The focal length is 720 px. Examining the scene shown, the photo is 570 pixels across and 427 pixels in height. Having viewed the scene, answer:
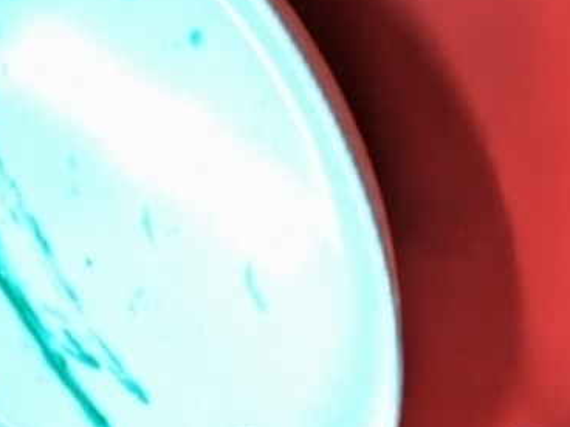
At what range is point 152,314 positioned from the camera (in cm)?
16.3

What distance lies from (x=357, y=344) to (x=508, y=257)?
0.112 feet

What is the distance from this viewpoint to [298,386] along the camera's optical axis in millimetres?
150

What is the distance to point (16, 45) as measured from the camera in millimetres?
150

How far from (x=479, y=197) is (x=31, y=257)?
109mm

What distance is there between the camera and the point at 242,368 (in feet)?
0.511

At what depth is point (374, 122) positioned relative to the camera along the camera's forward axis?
125mm

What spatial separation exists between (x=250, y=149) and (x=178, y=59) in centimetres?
2.0

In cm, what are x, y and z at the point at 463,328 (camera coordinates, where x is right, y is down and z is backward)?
(3.4, 2.2, -13.2)

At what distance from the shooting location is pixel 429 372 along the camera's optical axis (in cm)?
13.9

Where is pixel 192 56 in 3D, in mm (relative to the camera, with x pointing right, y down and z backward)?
(-16, -27, -130)

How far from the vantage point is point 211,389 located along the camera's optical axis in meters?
0.163

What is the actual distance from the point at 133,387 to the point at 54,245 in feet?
0.130

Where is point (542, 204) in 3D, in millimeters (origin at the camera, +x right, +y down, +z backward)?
(42, -1, -115)

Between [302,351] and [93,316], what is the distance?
0.186 feet

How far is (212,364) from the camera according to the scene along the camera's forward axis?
0.524ft

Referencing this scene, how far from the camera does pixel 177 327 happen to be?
160 millimetres
